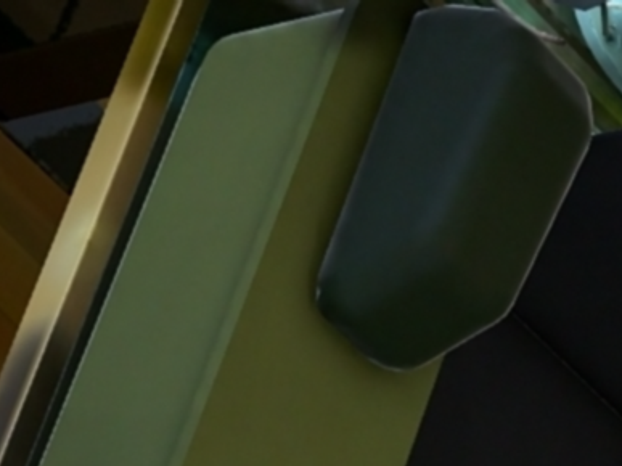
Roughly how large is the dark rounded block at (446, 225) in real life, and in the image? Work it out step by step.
Physical span ≈ 19.9 cm
Edges: (393, 371), (522, 24)
Span in the image = sqrt((522 - 393)^2 + (371 - 24)^2) = 370 px
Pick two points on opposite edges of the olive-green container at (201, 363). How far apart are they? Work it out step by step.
Physical span ≈ 18.3 cm
Edges: (96, 321), (416, 434)
Span in the image = sqrt((416 - 96)^2 + (434 - 321)^2) = 339 px
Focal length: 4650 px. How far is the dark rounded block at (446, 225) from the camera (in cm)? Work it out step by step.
Distance = focal length * physical span / span in the image = 4650 * 19.9 / 370 = 250.1 cm
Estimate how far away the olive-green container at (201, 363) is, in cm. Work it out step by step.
Distance = focal length * physical span / span in the image = 4650 * 18.3 / 339 = 251.0 cm
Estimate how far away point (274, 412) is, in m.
2.44
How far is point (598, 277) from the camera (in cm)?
271.8
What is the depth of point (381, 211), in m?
2.47
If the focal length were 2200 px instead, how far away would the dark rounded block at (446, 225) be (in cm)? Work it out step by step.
Distance = focal length * physical span / span in the image = 2200 * 19.9 / 370 = 118.3 cm
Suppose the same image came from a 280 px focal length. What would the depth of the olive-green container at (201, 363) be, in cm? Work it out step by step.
Distance = focal length * physical span / span in the image = 280 * 18.3 / 339 = 15.1 cm
